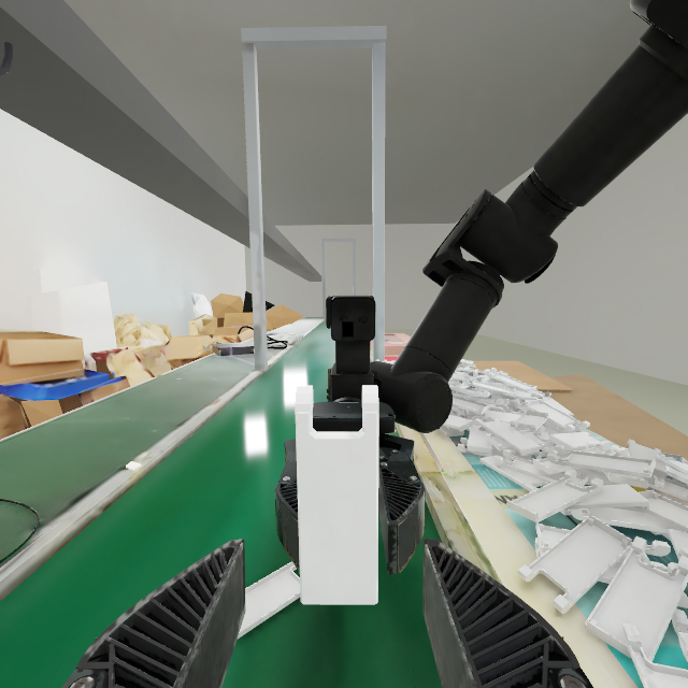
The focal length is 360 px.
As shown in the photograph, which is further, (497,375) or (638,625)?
(497,375)

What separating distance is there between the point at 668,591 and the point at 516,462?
23.6 cm

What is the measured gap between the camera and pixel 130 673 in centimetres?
7.5

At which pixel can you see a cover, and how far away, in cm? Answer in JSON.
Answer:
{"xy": [333, 496], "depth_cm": 16.5}

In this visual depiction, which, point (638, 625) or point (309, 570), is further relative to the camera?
point (638, 625)

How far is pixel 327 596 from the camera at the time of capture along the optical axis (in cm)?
17.2

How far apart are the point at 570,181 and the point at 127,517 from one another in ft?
2.22

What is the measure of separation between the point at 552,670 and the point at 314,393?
38.61 inches

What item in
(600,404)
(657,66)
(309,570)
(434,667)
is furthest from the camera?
(600,404)

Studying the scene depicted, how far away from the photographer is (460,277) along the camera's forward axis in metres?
0.49

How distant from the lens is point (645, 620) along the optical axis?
0.866ft

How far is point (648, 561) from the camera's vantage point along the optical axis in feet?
1.03

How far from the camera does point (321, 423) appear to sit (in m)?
0.29

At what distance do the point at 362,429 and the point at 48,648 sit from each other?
33.0 cm

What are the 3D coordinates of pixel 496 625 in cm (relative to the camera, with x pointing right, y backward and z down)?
(3.8, -8.9, 7.0)

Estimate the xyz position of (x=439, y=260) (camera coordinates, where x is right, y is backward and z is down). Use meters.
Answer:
(0.135, -0.509, -0.118)

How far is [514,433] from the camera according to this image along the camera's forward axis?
22.26 inches

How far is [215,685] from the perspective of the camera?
0.09m
